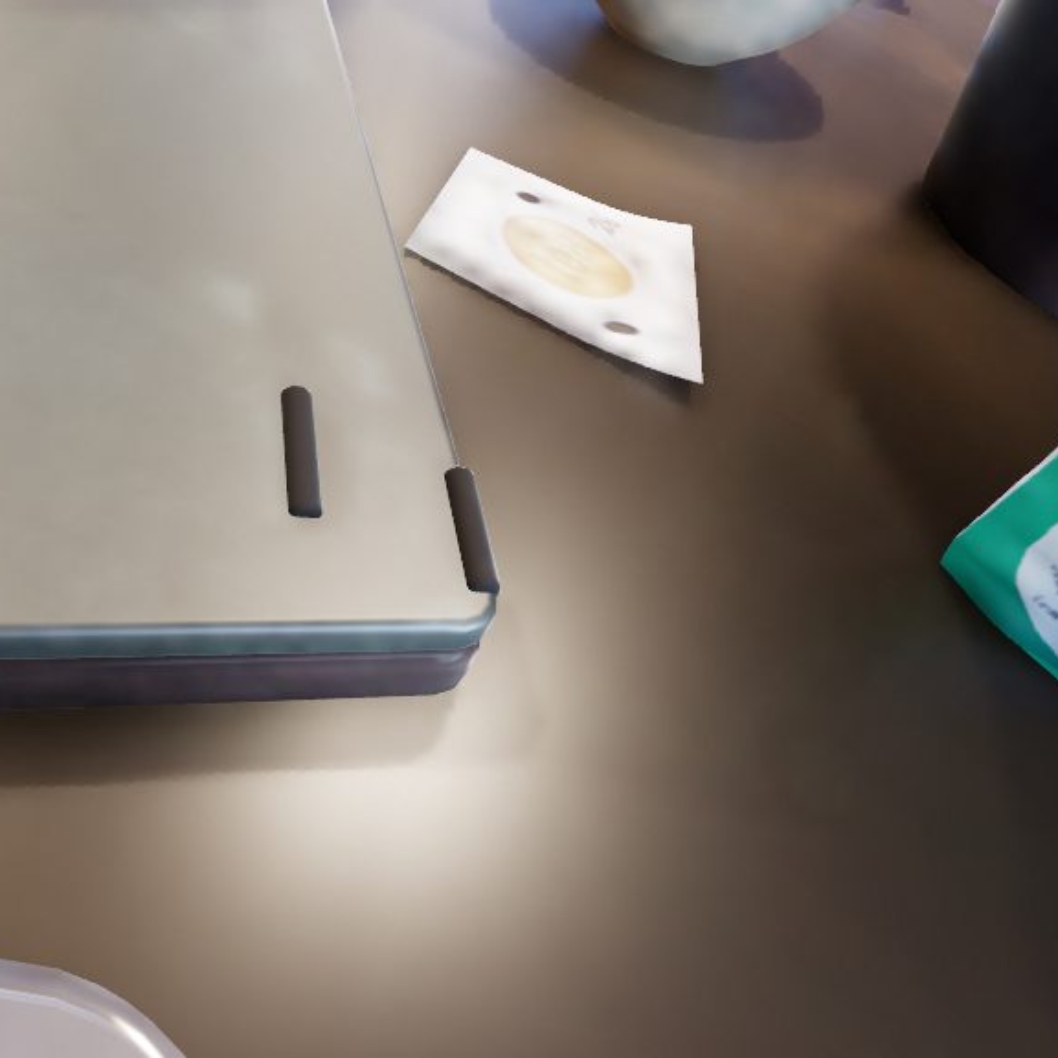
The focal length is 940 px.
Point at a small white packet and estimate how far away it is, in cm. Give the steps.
Location: (544, 250)
Edges: (428, 210), (697, 307)
Size in pixels = sqrt((697 - 428)**2 + (307 - 210)**2) = 286 px
True size ~ 8.8 cm
Distance from the camera = focal length * true size / size in pixels = 940 * 8.8 / 286 = 28.9 cm
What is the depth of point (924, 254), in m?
0.371
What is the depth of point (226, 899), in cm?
14.4
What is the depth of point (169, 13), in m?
0.289
